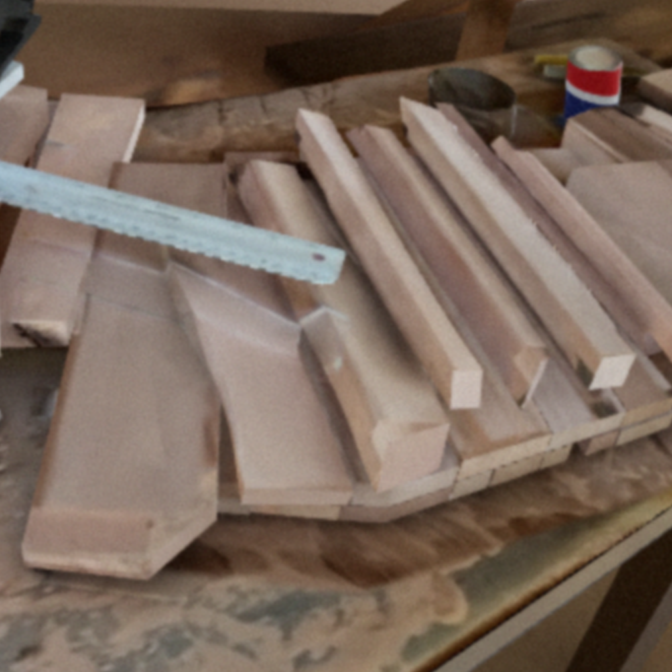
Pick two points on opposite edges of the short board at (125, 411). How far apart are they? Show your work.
Real size: about 9.4 cm
Opposite edges: (57, 395), (218, 434)
Size in pixels = sqrt((218 - 57)^2 + (434 - 395)^2) = 166 px
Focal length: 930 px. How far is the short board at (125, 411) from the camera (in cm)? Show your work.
Depth = focal length * real size / size in pixels = 930 * 9.4 / 166 = 52.7 cm
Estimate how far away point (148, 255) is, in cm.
61.0
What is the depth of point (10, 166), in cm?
56.8
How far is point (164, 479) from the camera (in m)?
0.492
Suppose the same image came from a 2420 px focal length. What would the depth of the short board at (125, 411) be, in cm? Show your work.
Depth = focal length * real size / size in pixels = 2420 * 9.4 / 166 = 137.0 cm
